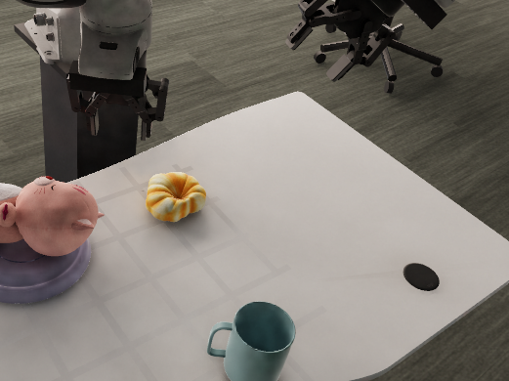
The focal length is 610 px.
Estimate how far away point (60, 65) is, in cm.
107.9
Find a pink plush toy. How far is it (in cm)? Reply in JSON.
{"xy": [45, 225], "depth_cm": 80.6}
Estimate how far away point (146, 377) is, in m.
0.777
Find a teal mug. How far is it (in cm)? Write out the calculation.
Position in the image: (262, 341)
Edges: (208, 340), (294, 340)
Size in pixels = 294 − 208 = 86 px
Actual size ≈ 10.8 cm
Distance from the camera = focal length × actual size ÷ size in pixels = 610 × 10.8 ÷ 86 = 76.6 cm
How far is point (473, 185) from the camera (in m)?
2.359
